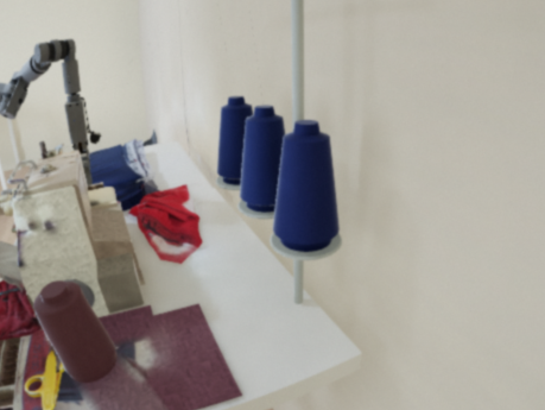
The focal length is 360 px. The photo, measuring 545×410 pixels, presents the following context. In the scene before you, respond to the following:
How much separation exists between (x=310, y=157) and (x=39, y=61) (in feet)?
2.218

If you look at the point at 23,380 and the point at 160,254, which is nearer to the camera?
the point at 23,380

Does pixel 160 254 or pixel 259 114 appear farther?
pixel 160 254

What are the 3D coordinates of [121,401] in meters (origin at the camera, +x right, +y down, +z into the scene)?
(-0.178, 0.229, 0.360)

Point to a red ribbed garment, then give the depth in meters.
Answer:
[165,210], 0.760 meters

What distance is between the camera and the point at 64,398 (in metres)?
0.352

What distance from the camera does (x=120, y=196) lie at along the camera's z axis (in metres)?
0.852

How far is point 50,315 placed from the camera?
330 mm

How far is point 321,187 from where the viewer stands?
1.192 ft

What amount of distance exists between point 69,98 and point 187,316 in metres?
0.587

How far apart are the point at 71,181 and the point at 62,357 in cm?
24.1

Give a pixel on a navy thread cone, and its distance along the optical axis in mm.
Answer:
[304, 188], 361 mm

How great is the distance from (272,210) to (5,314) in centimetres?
47.3

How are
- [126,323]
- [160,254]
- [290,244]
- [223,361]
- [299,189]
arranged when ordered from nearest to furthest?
[299,189] → [290,244] → [223,361] → [126,323] → [160,254]

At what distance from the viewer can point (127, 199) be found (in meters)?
0.837

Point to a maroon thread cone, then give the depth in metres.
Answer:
(86, 354), 0.367 metres

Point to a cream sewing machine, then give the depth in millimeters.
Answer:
[63,214], 450 millimeters

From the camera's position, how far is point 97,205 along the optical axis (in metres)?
0.661

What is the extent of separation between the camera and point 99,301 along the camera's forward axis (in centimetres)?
48.8

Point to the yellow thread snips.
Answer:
(52, 383)

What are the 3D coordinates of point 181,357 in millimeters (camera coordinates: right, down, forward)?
(-118, 194, 431)

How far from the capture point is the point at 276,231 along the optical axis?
39.9 cm
